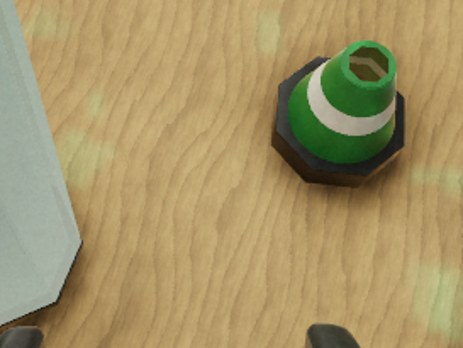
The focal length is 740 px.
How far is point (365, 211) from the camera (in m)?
0.192
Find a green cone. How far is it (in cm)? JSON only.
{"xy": [353, 99], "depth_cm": 16.9}
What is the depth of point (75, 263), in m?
0.184
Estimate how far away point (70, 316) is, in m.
0.181
